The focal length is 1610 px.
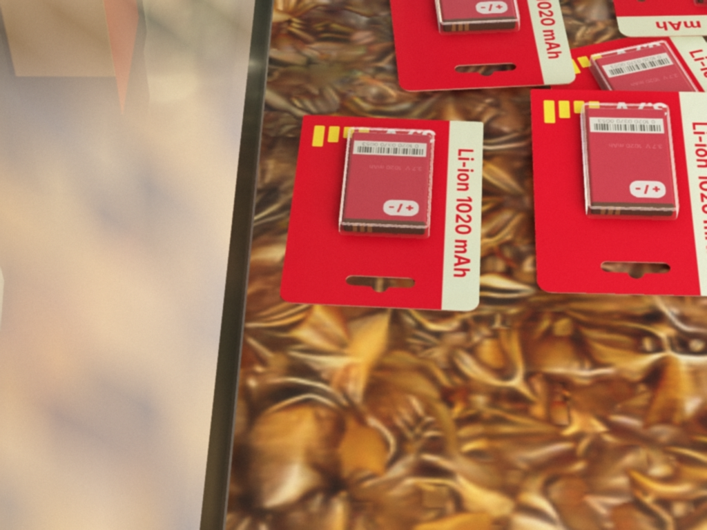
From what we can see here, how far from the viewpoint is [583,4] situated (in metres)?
0.768

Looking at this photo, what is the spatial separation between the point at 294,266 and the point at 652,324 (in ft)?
0.478

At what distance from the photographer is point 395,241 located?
2.182 ft

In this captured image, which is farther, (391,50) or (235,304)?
(391,50)

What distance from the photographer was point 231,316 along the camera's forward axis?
0.628 m

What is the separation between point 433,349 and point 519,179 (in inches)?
4.00

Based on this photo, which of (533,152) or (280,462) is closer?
(280,462)

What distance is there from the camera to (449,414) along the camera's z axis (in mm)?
607

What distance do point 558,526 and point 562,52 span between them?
255 millimetres

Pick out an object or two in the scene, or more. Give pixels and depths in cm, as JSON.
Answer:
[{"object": "red battery pack", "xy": [599, 198], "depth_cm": 66.5}]

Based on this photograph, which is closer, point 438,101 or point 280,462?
point 280,462

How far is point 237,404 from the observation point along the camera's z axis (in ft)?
2.005

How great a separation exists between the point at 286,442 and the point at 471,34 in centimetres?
24.4

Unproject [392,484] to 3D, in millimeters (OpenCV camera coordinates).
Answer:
(14, 80, 586)

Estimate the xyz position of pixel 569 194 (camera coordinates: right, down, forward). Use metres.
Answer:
(0.091, -0.030, 0.675)

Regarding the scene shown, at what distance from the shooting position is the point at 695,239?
66.0 cm

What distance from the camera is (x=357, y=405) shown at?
2.002 ft

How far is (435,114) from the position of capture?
28.25 inches
